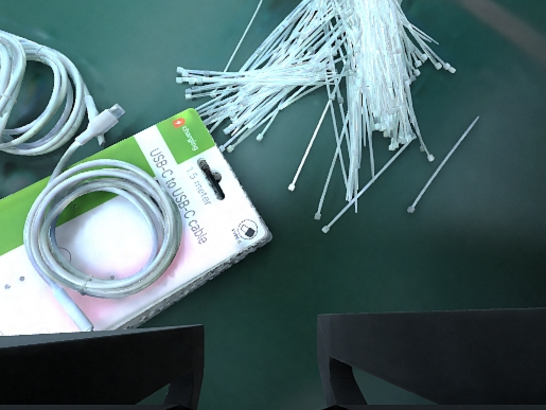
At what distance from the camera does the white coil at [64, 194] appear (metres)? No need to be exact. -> 0.16
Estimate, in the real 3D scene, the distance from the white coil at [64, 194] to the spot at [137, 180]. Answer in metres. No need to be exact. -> 0.04
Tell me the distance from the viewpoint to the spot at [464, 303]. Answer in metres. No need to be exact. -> 0.23
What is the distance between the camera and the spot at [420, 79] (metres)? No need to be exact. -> 0.25
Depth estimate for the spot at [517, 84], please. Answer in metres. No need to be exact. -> 0.26
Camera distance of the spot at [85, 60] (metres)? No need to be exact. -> 0.21
